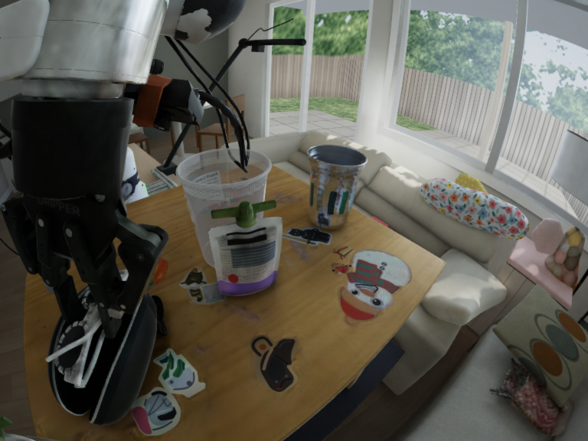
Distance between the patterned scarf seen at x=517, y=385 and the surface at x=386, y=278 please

87 cm

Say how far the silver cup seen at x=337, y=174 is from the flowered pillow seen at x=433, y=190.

115 cm

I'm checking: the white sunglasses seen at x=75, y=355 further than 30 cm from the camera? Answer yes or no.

No

